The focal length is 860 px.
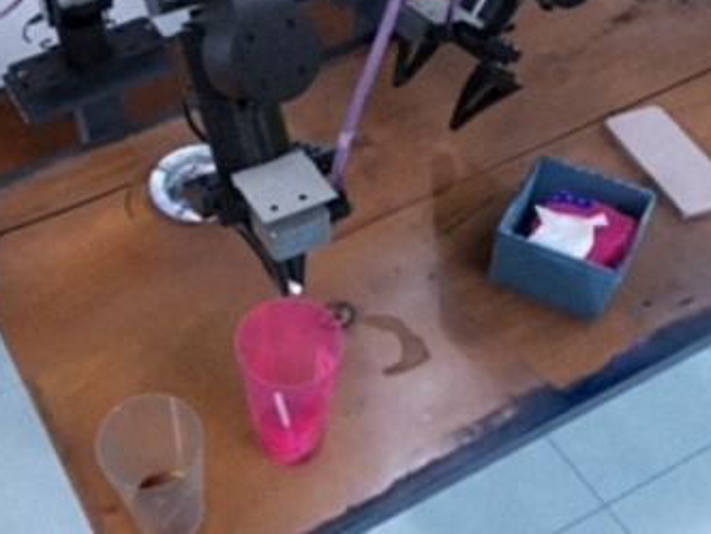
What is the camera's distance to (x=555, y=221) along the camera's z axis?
0.894 m

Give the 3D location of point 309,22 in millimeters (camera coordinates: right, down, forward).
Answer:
(-29, -141, 513)

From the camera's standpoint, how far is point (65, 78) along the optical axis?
1057 millimetres

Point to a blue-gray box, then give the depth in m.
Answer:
[521, 273], 0.901 m

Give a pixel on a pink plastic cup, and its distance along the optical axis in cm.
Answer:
(279,393), 66.1 cm

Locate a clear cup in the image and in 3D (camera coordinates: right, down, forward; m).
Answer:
(157, 464), at (-0.176, 0.175, 0.739)

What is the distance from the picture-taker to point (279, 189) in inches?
22.14

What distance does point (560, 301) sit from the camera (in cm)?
90.5

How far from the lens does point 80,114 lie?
1.148m

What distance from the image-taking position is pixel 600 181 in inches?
36.38

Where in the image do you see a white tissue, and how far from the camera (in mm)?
(577, 230), 880 mm

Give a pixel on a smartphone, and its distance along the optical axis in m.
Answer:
(694, 196), 1.012 m

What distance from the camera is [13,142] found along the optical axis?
1469mm

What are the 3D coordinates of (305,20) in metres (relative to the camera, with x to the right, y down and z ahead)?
(-0.032, -0.142, 0.511)

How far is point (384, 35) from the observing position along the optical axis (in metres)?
0.491
